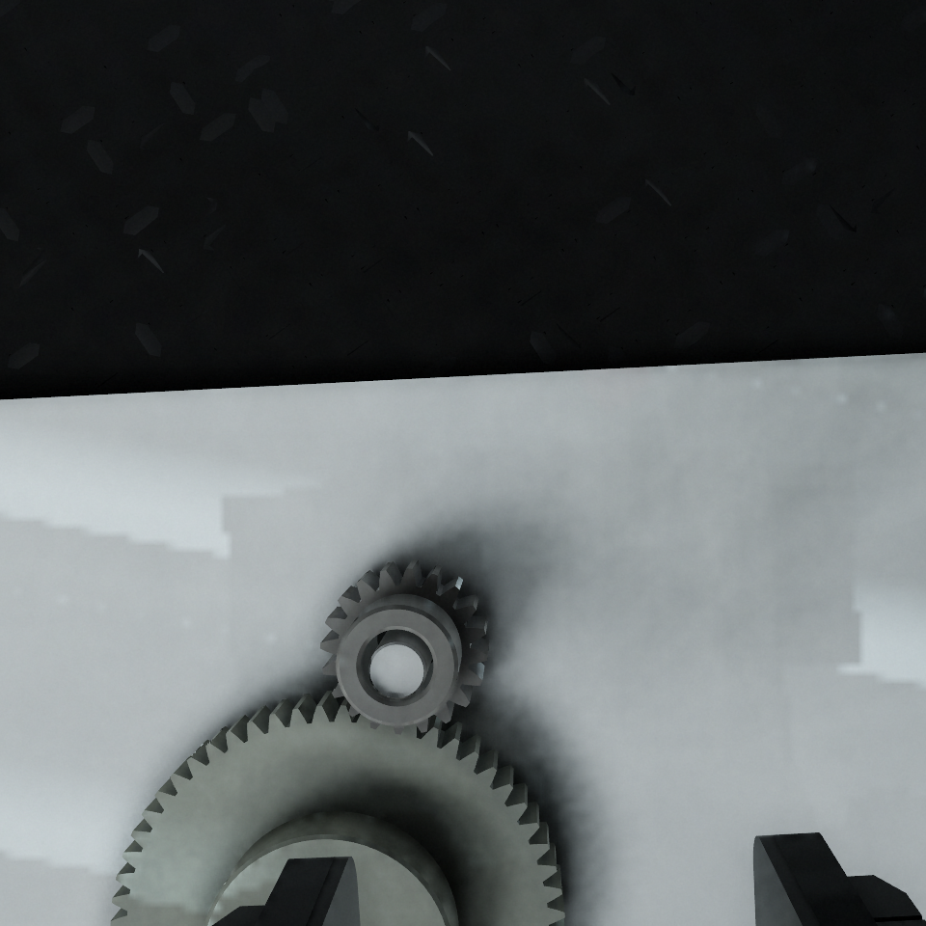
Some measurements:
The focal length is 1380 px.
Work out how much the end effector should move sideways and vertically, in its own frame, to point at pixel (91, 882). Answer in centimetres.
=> You'd move 6.7 cm to the left and 1.4 cm down.
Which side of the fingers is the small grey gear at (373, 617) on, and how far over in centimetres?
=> It comes to 2.3 cm to the left.
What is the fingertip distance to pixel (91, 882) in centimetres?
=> The fingertips are 8.5 cm from pixel (91, 882).
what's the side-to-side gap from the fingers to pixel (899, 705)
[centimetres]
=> Approximately 5.0 cm to the right.
